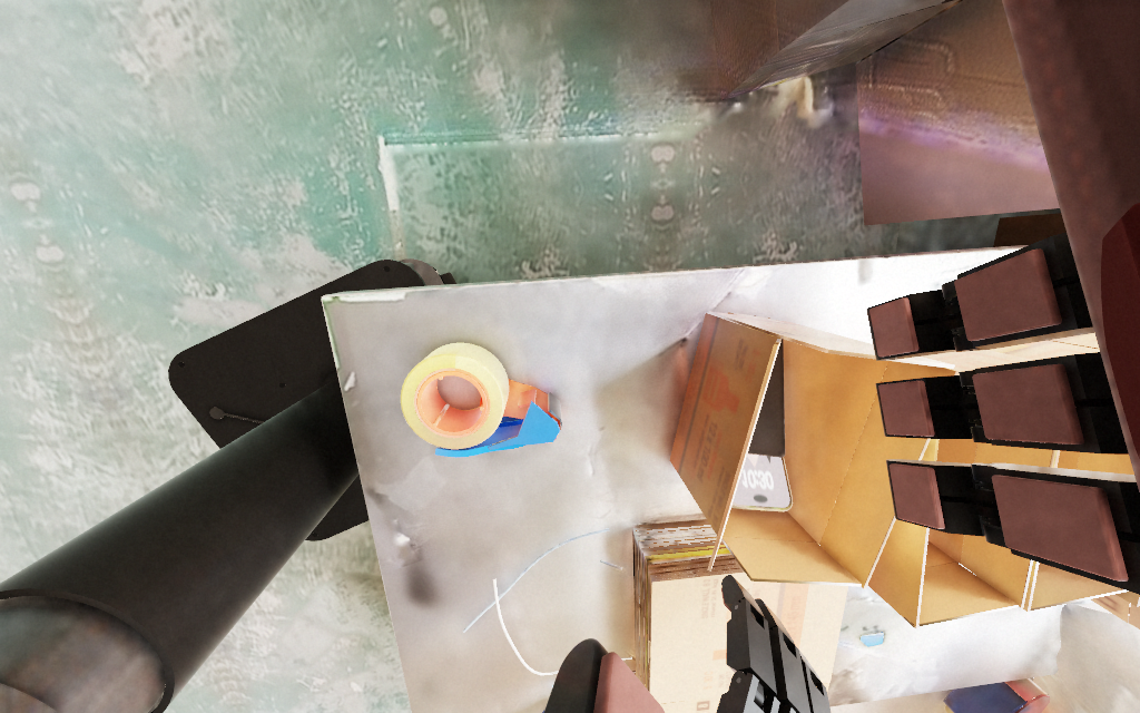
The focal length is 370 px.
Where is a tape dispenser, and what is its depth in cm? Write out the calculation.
Location: (452, 430)
Edge pixels: (401, 409), (535, 387)
Span in pixels = √((535 - 401)² + (409 - 387)²) = 136 px
True span ≈ 15.4 cm
Distance from the camera = focal length × true span / span in pixels = 370 × 15.4 / 136 = 41.9 cm
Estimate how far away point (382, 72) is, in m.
1.012
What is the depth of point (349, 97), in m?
1.020
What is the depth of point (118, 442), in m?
1.231
